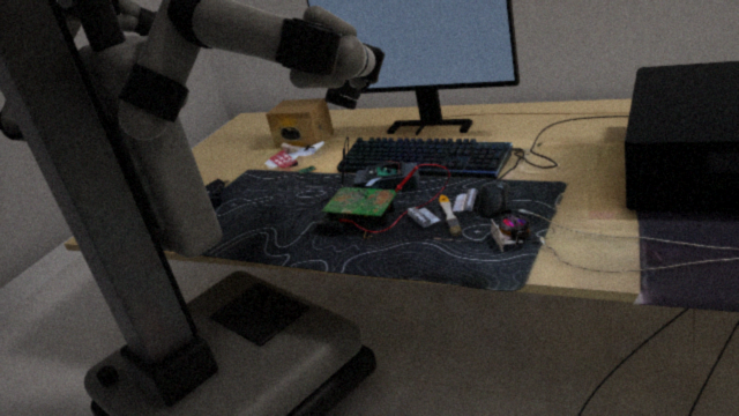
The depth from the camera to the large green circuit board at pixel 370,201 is 1.5 m.
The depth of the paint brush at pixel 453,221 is 1.4 m.
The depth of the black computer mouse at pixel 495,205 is 1.4 m.
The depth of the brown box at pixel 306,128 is 1.9 m.
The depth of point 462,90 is 2.6 m.
